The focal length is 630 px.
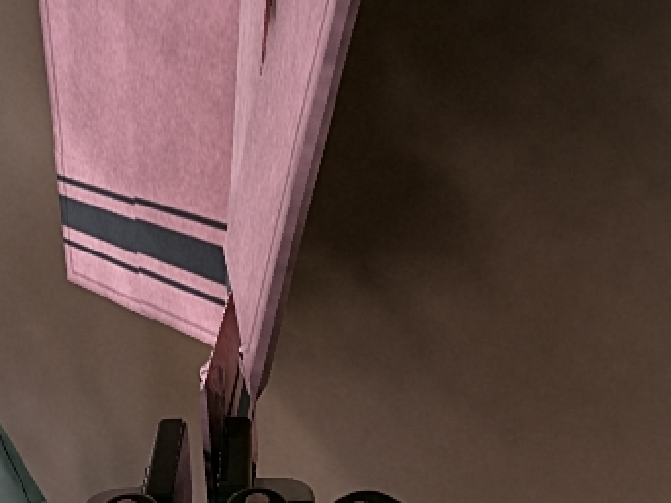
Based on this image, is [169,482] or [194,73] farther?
[194,73]

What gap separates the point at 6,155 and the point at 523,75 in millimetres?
315

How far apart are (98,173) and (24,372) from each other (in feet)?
0.698

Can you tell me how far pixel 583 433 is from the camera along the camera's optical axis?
0.713ft

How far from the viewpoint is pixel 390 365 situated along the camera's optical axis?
9.96 inches

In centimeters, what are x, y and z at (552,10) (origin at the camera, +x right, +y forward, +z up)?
(5.9, 18.8, 6.7)

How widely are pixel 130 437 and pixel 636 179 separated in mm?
316

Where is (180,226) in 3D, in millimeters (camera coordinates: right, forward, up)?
(-73, 292, 12)

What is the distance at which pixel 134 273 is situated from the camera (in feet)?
1.060

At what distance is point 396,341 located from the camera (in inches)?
9.78

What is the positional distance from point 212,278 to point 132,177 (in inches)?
2.62

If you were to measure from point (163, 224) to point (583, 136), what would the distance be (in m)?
0.187

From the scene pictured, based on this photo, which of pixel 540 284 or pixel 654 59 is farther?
pixel 540 284

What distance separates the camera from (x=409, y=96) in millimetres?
218

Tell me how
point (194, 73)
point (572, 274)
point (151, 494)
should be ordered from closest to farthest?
1. point (151, 494)
2. point (572, 274)
3. point (194, 73)

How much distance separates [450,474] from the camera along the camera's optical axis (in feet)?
0.824

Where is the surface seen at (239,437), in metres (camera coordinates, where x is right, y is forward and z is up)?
(-0.022, 0.145, -0.043)

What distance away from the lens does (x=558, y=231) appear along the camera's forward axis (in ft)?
0.670

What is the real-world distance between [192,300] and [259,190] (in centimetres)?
16.0

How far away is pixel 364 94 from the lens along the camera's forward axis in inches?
8.94

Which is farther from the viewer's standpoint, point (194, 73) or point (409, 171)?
point (194, 73)

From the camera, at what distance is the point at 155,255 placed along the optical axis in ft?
1.013

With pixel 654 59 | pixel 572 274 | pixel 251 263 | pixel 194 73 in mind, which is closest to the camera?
pixel 251 263
